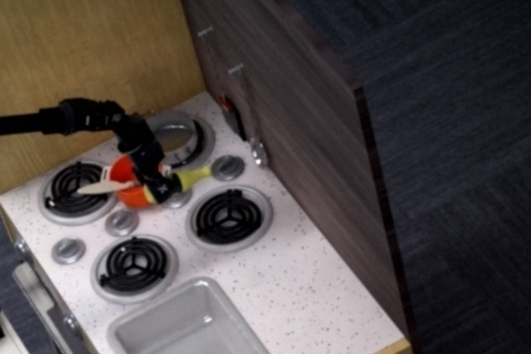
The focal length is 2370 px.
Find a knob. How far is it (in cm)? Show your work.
Position in the image: (70, 253)
Edge pixels: (51, 251), (85, 251)
Span in the image = 85 - 51 = 34 px
Physical span ~ 5.5 cm
Distance from the camera = focal length * physical span / span in the image = 2370 * 5.5 / 34 = 383.4 cm
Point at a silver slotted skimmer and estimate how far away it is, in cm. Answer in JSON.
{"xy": [259, 149], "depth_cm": 369.0}
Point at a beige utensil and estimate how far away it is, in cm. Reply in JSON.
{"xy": [98, 185], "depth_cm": 367.8}
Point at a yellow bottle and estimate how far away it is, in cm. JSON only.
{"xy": [183, 177], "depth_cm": 358.8}
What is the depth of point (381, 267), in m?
3.36
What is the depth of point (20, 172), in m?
3.79
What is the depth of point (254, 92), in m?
3.56
